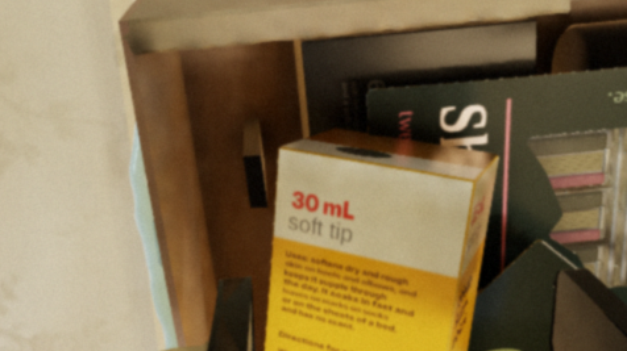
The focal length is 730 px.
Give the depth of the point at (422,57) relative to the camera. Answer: Looks like 21.7 centimetres.
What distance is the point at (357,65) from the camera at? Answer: It's about 21.5 centimetres away.
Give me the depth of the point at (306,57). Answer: Maybe 21.3 centimetres.
